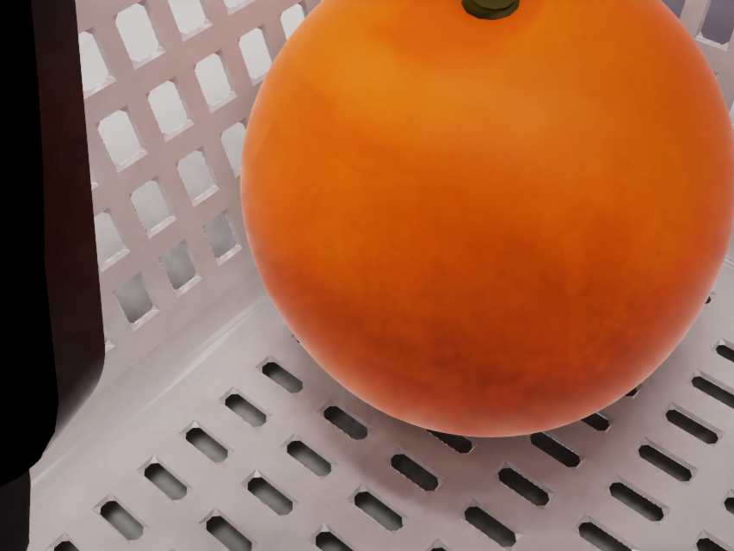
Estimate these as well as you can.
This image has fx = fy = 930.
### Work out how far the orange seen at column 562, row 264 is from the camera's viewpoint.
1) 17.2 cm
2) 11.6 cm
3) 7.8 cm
2

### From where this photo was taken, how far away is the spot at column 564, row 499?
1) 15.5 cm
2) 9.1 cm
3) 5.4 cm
1

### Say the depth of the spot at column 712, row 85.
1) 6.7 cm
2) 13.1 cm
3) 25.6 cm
2

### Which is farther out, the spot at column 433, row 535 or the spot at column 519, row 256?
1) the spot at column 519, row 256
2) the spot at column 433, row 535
2

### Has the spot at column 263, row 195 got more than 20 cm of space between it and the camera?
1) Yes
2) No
2

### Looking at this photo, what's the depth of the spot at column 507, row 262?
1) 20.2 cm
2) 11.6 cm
2

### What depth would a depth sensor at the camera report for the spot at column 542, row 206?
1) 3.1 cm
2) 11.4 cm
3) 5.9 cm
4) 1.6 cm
2

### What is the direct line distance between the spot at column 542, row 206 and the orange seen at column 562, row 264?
0.8 cm

